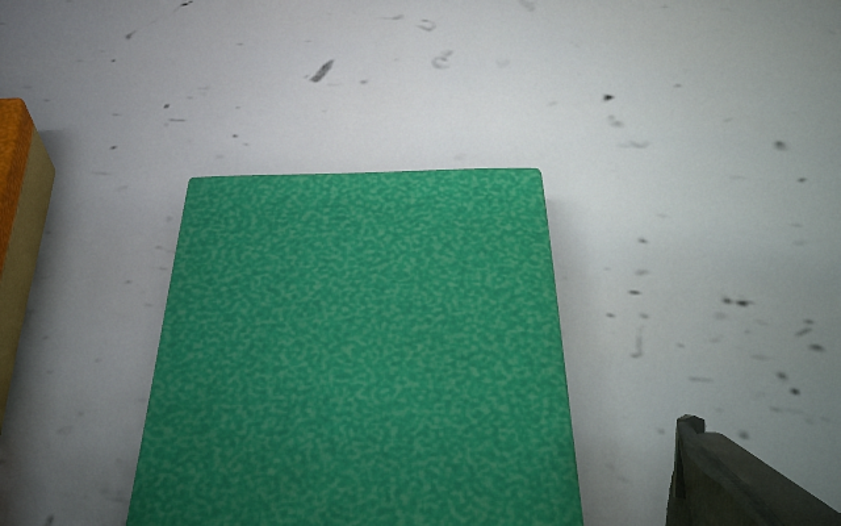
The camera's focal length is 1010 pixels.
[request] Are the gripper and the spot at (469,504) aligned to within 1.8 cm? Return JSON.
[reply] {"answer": false}
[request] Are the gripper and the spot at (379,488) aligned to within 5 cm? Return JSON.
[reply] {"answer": true}
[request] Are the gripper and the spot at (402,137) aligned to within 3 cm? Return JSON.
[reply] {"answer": true}
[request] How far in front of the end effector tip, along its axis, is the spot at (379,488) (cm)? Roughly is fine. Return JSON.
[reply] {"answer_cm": 3}
